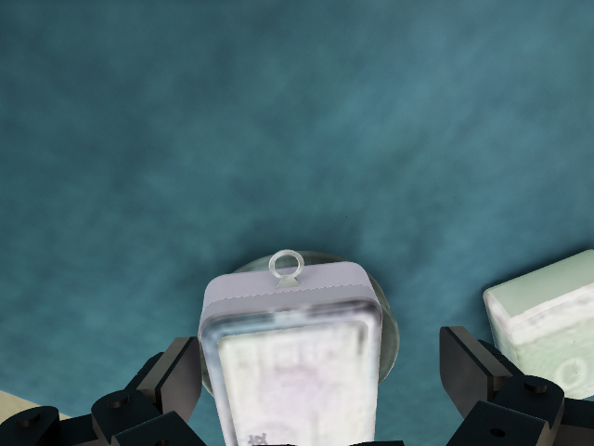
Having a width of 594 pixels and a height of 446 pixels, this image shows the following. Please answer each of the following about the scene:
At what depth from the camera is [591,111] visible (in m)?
0.150

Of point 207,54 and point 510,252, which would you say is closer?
point 207,54

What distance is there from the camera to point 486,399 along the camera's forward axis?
0.343 ft

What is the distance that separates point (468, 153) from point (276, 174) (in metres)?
0.074

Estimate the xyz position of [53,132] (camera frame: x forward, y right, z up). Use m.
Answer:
(0.133, -0.081, 0.030)

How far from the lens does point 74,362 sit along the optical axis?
0.184m

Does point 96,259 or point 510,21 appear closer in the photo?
point 510,21

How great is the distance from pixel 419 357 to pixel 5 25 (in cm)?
21.5

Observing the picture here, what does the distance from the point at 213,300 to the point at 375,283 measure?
0.238ft

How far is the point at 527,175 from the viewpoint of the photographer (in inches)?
6.34

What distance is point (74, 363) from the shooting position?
185 millimetres

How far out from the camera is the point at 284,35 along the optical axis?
0.127 meters

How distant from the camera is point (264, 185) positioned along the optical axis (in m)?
0.151

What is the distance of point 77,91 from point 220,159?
1.94 inches

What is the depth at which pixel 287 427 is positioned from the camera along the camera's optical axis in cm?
15.5

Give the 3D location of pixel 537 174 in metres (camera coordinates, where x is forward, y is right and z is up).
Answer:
(0.161, 0.096, 0.020)

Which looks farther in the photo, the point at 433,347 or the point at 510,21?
the point at 433,347
